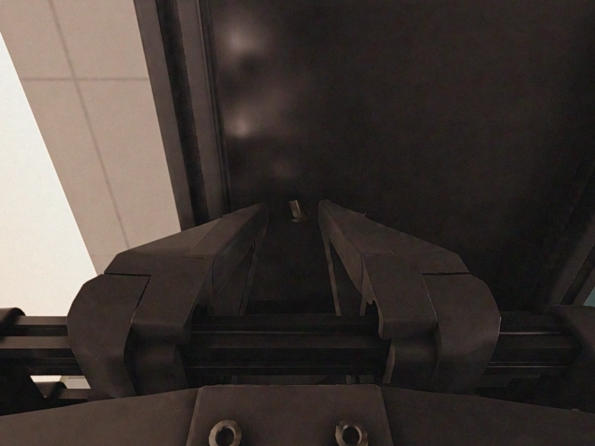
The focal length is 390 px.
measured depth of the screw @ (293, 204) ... 17.4 cm.
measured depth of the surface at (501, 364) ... 9.0 cm.
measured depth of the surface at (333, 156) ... 16.6 cm.
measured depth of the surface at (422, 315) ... 8.1 cm.
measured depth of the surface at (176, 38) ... 12.6 cm.
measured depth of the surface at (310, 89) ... 14.9 cm.
